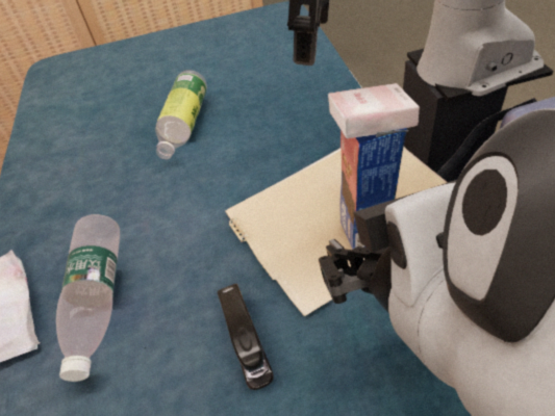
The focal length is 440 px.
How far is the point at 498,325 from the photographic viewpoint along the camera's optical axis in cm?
20.3

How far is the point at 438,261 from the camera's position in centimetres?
28.8

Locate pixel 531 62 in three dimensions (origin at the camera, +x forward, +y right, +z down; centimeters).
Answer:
(81.7, 46.9, -26.8)

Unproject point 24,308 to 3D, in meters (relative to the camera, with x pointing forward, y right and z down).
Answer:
(0.584, -0.331, 0.132)

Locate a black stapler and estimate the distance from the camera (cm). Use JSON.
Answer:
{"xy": [251, 342], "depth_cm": 47.6}

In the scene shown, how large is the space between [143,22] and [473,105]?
909 millimetres

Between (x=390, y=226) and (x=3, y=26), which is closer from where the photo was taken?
(x=390, y=226)

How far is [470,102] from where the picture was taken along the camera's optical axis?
0.826 m

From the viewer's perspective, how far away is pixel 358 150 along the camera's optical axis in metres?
0.441

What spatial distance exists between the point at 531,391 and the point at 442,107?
70.9cm

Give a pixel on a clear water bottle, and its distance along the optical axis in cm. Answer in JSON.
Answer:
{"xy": [76, 320], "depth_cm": 51.8}

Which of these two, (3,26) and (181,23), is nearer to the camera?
(3,26)

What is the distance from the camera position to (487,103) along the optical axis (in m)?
0.838

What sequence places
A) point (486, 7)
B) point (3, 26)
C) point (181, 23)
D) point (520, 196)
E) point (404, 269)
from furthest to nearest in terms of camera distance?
point (181, 23), point (3, 26), point (486, 7), point (404, 269), point (520, 196)

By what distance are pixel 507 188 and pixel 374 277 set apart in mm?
183

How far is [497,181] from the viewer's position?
20.7 cm

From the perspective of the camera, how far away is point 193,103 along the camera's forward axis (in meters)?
0.807

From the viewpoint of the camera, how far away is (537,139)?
195 mm

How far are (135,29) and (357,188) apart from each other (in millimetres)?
1019
